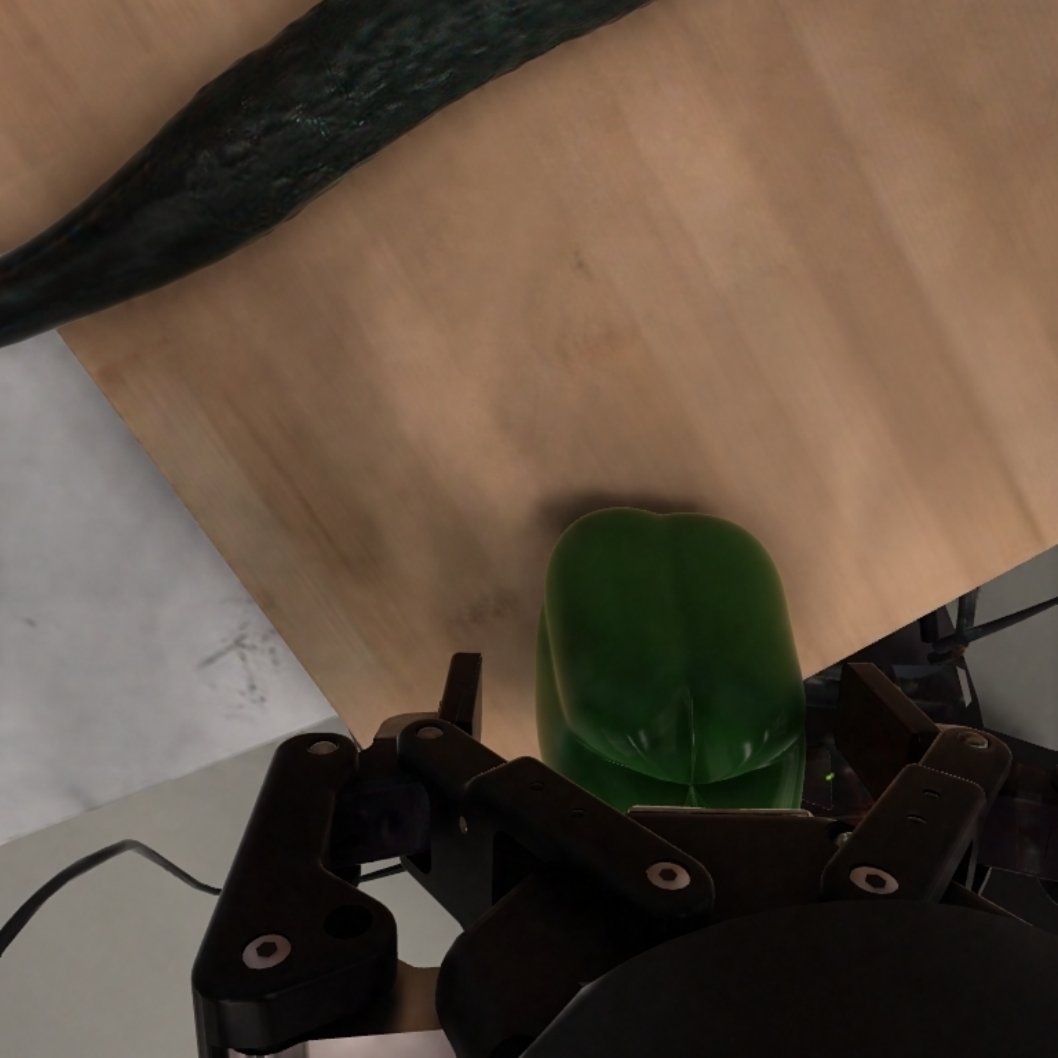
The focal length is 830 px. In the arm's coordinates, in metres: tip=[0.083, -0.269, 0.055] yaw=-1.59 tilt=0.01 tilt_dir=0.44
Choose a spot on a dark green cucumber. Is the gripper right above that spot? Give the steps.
Dark green cucumber: pixel (340, 72)
Going straight down, the gripper lands at: (638, 618)
Offset right in the image ≈ -0.077 m
Offset up in the image ≈ 0.141 m
Image right, in the arm's axes = (cos(yaw), sin(yaw)) = (cos(-1.59), sin(-1.59)) = (-0.019, -1.000)
Image up, in the arm's axes = (-sin(yaw), cos(yaw)) = (1.000, -0.019)
Move = offset right × image right + offset up × image up = -0.077 × (-0.019, -1.000) + 0.141 × (1.000, -0.019) = (0.142, 0.074) m
Target = tip + move = (0.083, -0.269) + (0.142, 0.074) = (0.225, -0.195) m
Length of the move = √(0.142² + 0.074²) = 0.160 m
Lined up (within 0.02 m)? 0.160 ≥ 0.02, so no
